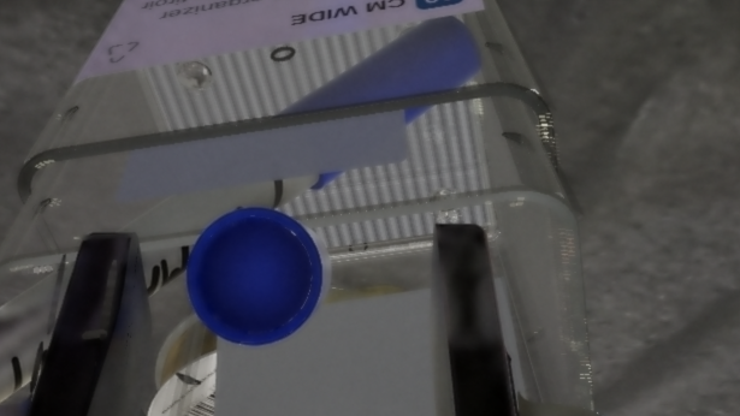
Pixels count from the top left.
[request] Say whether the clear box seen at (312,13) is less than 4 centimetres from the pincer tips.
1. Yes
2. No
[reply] 2. No
